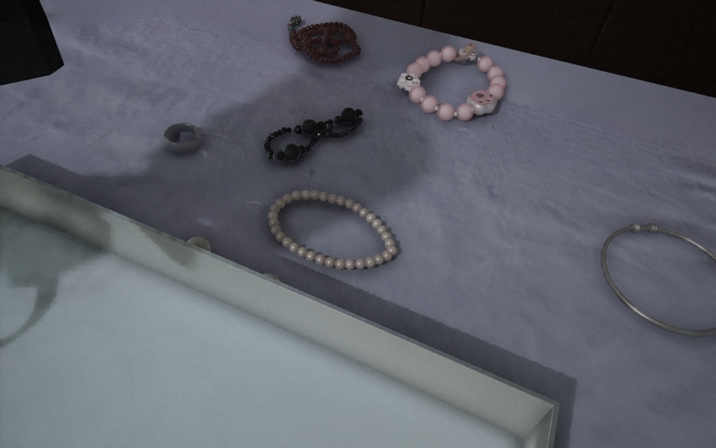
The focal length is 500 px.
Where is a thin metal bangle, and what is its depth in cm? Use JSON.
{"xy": [651, 229], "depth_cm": 29.8}
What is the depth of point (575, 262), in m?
0.282
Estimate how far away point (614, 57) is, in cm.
123.3
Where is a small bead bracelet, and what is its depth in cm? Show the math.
Position in the image: (325, 196)
Edge pixels: (269, 212), (397, 249)
Size in pixels = √((397 - 269)² + (249 - 212)²) = 133 px
Actual size ≈ 7.5 cm
Depth = focal length · actual size / size in pixels = 500 · 7.5 / 133 = 28.2 cm
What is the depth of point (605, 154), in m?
0.347
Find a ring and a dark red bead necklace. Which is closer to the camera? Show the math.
Ring: at (189, 147), depth ≈ 32.0 cm
Dark red bead necklace: at (312, 50), depth ≈ 40.6 cm
Comparison: 32.0 < 40.6
Closer to the camera: ring
